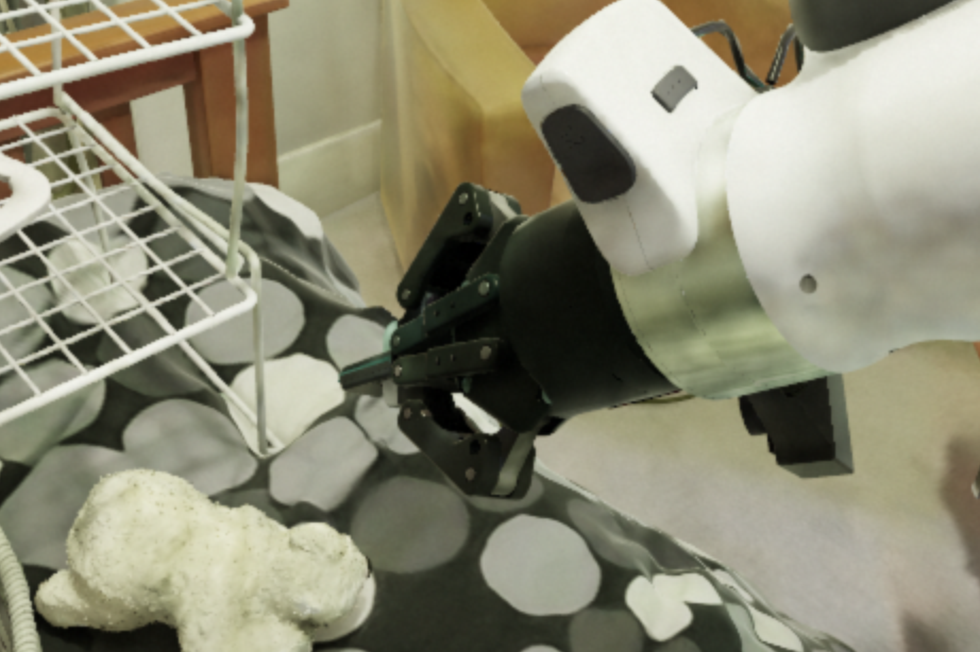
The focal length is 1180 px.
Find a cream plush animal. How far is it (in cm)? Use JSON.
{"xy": [198, 559], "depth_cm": 65.1}
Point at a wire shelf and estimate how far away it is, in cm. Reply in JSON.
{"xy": [11, 88], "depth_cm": 51.1}
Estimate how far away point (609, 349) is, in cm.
37.7
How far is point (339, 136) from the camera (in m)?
2.35
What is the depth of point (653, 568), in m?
0.82
